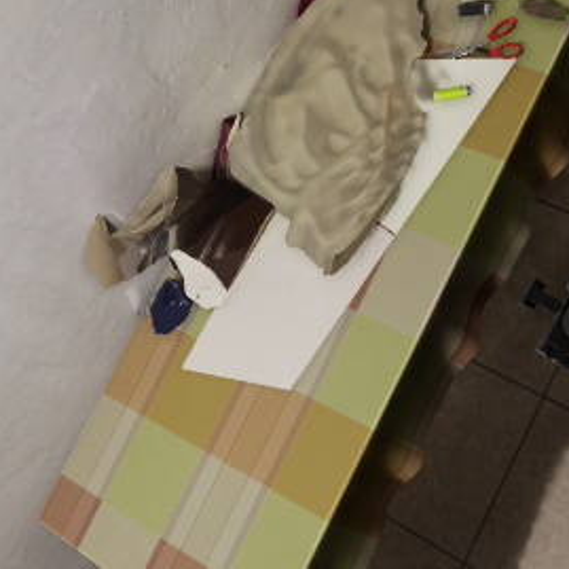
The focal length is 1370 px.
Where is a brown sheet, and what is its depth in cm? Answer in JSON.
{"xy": [187, 210], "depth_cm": 260.5}
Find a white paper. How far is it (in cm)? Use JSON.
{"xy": [436, 147], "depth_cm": 248.4}
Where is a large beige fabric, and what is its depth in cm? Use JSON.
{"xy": [354, 125], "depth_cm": 257.6}
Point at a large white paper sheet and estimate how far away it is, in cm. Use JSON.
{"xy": [233, 341], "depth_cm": 255.7}
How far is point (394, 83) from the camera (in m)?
2.547
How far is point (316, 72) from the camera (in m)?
2.623
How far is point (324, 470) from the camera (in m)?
2.385
